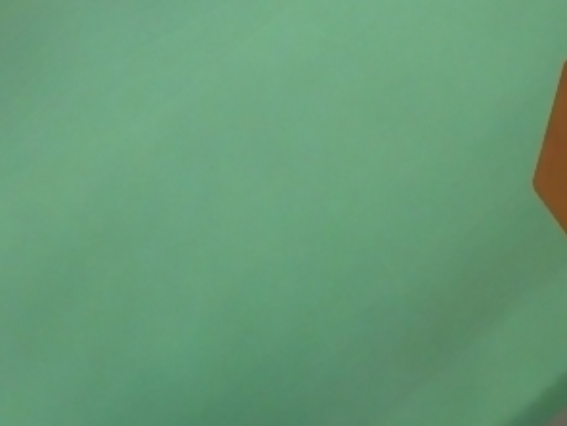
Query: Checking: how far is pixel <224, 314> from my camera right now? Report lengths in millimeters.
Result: 175 millimetres
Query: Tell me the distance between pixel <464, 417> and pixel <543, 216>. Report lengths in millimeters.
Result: 50 millimetres
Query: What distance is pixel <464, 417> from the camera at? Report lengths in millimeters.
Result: 179 millimetres
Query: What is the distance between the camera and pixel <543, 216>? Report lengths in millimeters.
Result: 186 millimetres
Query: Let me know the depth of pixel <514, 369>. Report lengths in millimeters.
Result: 181 millimetres
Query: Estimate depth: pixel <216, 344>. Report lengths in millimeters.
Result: 174 millimetres
